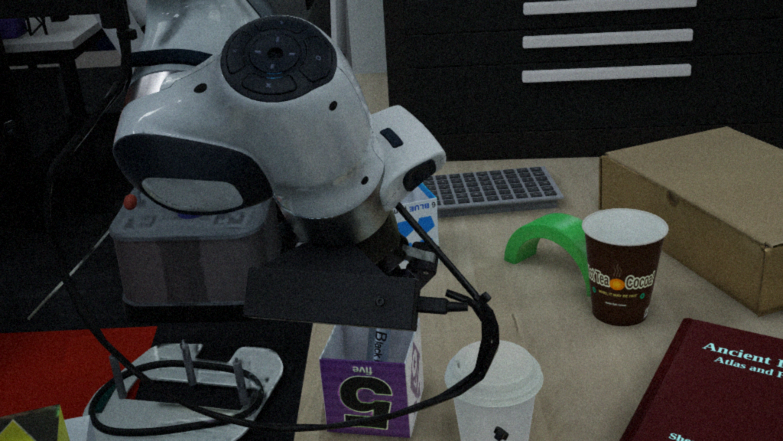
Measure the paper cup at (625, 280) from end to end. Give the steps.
Physical size: about 13.1 cm
Edge pixels: (625, 208), (625, 325)
Size in pixels = 325 - 208 = 117 px
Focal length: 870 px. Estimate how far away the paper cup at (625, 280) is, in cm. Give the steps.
Distance = focal length * physical size / size in pixels = 870 * 13.1 / 117 = 97.4 cm
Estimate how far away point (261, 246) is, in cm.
265.5
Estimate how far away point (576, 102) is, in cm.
137.2
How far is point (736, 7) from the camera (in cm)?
129.5
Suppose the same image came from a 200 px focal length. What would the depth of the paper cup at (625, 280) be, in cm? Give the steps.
Distance = focal length * physical size / size in pixels = 200 * 13.1 / 117 = 22.4 cm
